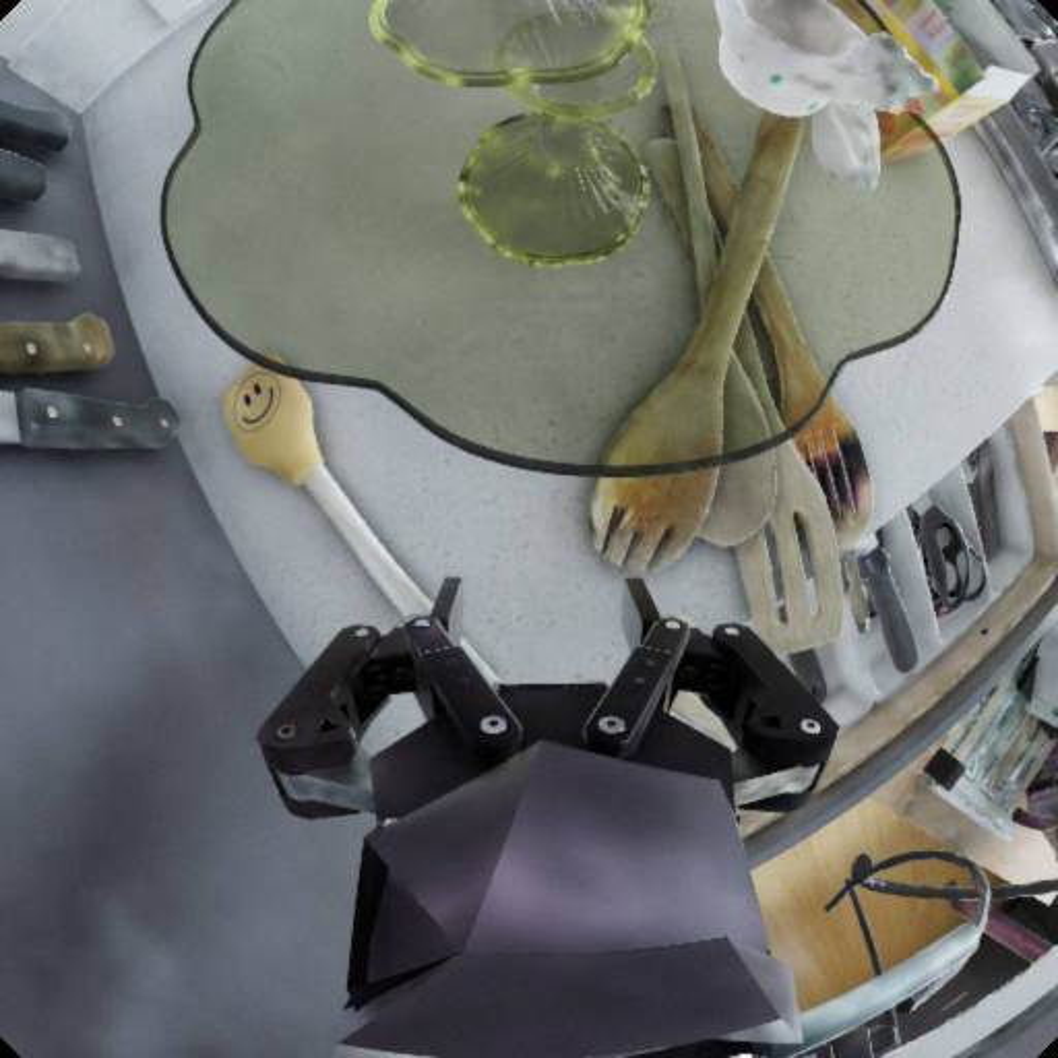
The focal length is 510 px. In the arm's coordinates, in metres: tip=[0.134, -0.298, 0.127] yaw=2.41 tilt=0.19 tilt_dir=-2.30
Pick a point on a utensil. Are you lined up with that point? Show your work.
Utensil: pixel (277, 437)
Spot straight below the gripper: (542, 563)
Gap right in the image ≈ -0.141 m
Gap up in the image ≈ 0.068 m
Image right, in the arm's axes = (cos(yaw), sin(yaw)) = (cos(2.41), sin(2.41)) = (-0.744, 0.668)
Image up, in the arm's axes = (-sin(yaw), cos(yaw)) = (-0.668, -0.744)
Move = gap right * image right + gap up * image up = -0.141 * (-0.744, 0.668) + 0.068 * (-0.668, -0.744) = (0.059, -0.145) m
Goal = tip + move = (0.134, -0.298) + (0.059, -0.145) = (0.193, -0.443) m
Length of the move = sqrt(0.059^2 + (-0.145)^2) = 0.157 m
Lined up (within 0.02 m)? 0.157 >= 0.02, so no
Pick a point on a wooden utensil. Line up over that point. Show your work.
Wooden utensil: pixel (672, 511)
Spot straight below the gripper: (542, 563)
Gap right in the image ≈ 0.064 m
Gap up in the image ≈ 0.029 m
Image right, in the arm's axes = (cos(yaw), sin(yaw)) = (cos(2.41), sin(2.41)) = (-0.744, 0.668)
Image up, in the arm's axes = (-sin(yaw), cos(yaw)) = (-0.668, -0.744)
Move = gap right * image right + gap up * image up = 0.064 * (-0.744, 0.668) + 0.029 * (-0.668, -0.744) = (-0.067, 0.021) m
Goal = tip + move = (0.134, -0.298) + (-0.067, 0.021) = (0.067, -0.277) m
Length of the move = sqrt((-0.067)^2 + 0.021^2) = 0.070 m
Lined up already (within 0.02 m)? 0.070 >= 0.02, so no
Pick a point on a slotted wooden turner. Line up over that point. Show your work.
Slotted wooden turner: pixel (751, 556)
Spot straight below the gripper: (542, 563)
Gap right in the image ≈ 0.112 m
Gap up in the image ≈ 0.004 m
Image right, in the arm's axes = (cos(yaw), sin(yaw)) = (cos(2.41), sin(2.41)) = (-0.744, 0.668)
Image up, in the arm's axes = (-sin(yaw), cos(yaw)) = (-0.668, -0.744)
Move = gap right * image right + gap up * image up = 0.112 * (-0.744, 0.668) + 0.004 * (-0.668, -0.744) = (-0.086, 0.072) m
Goal = tip + move = (0.134, -0.298) + (-0.086, 0.072) = (0.048, -0.226) m
Length of the move = sqrt((-0.086)^2 + 0.072^2) = 0.112 m
Lined up already (within 0.02 m)? 0.112 >= 0.02, so no
